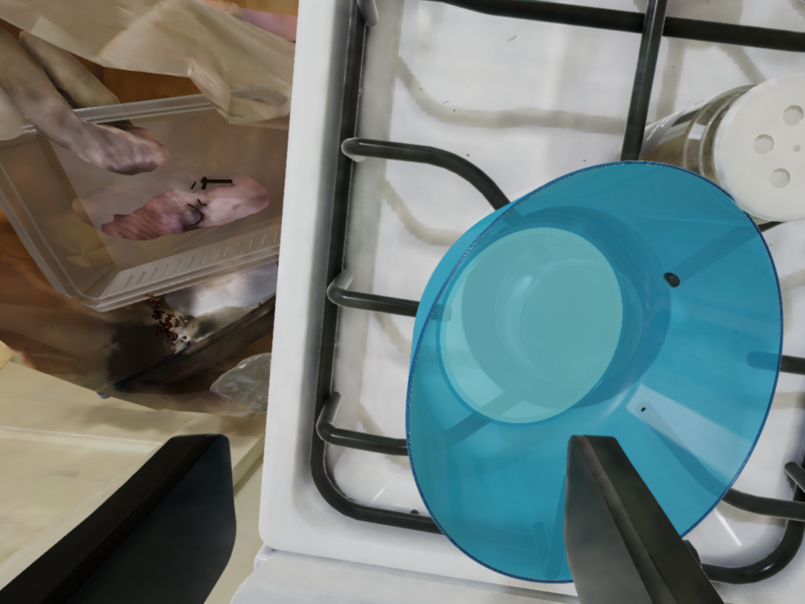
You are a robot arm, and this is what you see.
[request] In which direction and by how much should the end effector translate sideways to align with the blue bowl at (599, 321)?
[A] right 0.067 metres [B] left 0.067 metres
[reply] [A] right 0.067 metres
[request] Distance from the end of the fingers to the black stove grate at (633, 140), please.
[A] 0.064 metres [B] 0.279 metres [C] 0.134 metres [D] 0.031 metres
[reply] [C] 0.134 metres
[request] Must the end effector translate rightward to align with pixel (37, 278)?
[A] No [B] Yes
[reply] [A] No
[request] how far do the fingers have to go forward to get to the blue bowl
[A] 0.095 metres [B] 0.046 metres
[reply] [A] 0.095 metres
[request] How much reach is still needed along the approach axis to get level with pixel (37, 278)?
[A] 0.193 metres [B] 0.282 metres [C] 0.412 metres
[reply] [B] 0.282 metres
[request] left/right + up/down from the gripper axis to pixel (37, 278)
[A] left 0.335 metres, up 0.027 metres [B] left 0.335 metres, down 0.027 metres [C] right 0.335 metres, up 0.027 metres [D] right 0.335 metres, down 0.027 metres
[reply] [B] left 0.335 metres, down 0.027 metres
